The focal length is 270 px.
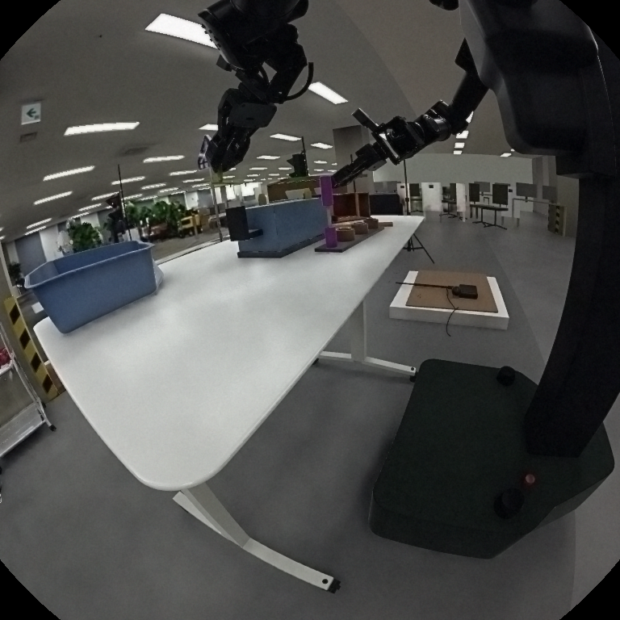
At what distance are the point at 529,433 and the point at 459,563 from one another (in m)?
0.437

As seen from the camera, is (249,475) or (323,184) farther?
(249,475)

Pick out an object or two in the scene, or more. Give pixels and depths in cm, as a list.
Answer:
- white box (468, 320): 163.9 cm
- blue bin (76, 278): 28.8 cm
- blue rectangular box (274, 221): 49.2 cm
- brown board (439, 296): 190.0 cm

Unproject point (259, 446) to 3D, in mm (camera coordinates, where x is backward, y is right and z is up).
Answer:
(-1028, -209, -564)

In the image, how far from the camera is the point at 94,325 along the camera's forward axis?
31.8 centimetres

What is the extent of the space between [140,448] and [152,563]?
942 millimetres

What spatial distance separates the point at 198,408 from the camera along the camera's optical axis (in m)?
0.162

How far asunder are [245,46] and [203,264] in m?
0.446

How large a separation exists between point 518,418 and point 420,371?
0.374 meters

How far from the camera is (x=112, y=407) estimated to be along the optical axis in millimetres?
162

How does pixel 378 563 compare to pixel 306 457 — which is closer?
pixel 378 563

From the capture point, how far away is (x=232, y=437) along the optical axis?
0.139 metres

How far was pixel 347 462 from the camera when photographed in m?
0.913

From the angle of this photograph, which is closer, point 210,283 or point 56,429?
point 210,283

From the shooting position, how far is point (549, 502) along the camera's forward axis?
33.4 cm

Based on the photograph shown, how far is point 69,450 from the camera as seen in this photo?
3.041 ft

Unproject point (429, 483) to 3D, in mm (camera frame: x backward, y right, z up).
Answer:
(-490, 270, -392)

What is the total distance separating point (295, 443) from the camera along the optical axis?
102.7cm
